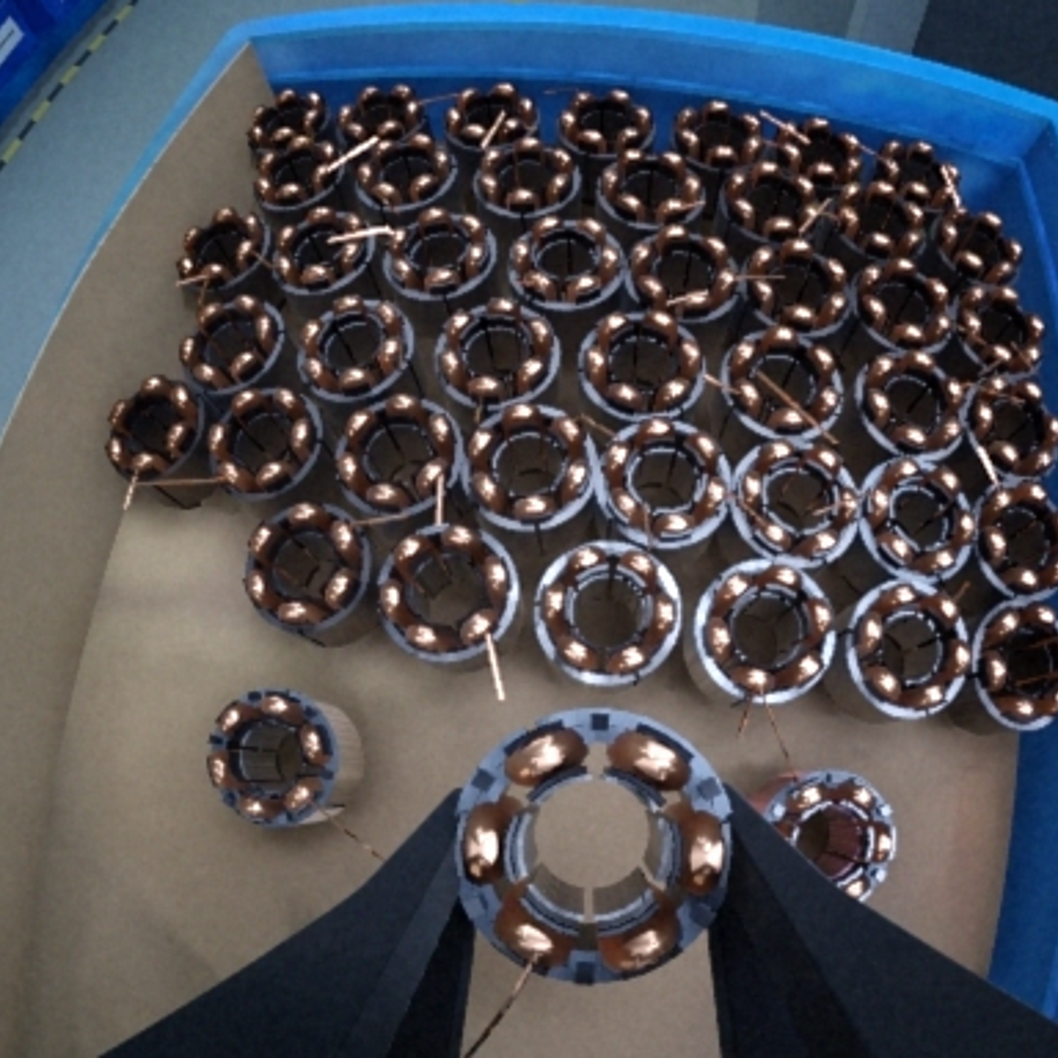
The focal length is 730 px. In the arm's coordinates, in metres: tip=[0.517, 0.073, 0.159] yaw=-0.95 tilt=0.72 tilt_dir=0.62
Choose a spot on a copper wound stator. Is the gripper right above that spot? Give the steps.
Copper wound stator: at (858, 874)
Going straight down, the gripper lands at: (586, 794)
Gap right in the picture ≈ 0.067 m
Gap up in the picture ≈ -0.023 m
Picture right, in the arm's axes = (cos(yaw), sin(yaw)) = (cos(-0.95), sin(-0.95)) = (0.582, -0.813)
Picture up, in the arm's axes = (-sin(yaw), cos(yaw)) = (0.813, 0.582)
Move = gap right × picture right + gap up × picture up = 0.067 × (0.582, -0.813) + (-0.023) × (0.813, 0.582) = (0.020, -0.068) m
New position = tip + move = (0.517, 0.073) + (0.020, -0.068) = (0.537, 0.005) m
Distance to move = √(0.020² + (-0.068)²) = 0.071 m
Lined up (within 0.02 m)? 0.071 ≥ 0.02, so no
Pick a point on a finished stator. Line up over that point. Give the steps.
Finished stator: at (701, 486)
Going straight down, the gripper lands at: (586, 794)
Gap right in the picture ≈ 0.031 m
Gap up in the picture ≈ 0.080 m
Picture right, in the arm's axes = (cos(yaw), sin(yaw)) = (cos(-0.95), sin(-0.95)) = (0.582, -0.813)
Picture up, in the arm's axes = (-sin(yaw), cos(yaw)) = (0.813, 0.582)
Move = gap right × picture right + gap up × picture up = 0.031 × (0.582, -0.813) + 0.080 × (0.813, 0.582) = (0.083, 0.021) m
New position = tip + move = (0.517, 0.073) + (0.083, 0.021) = (0.600, 0.094) m
Distance to move = √(0.083² + 0.021²) = 0.086 m
Lined up already (within 0.02 m)? 0.086 ≥ 0.02, so no
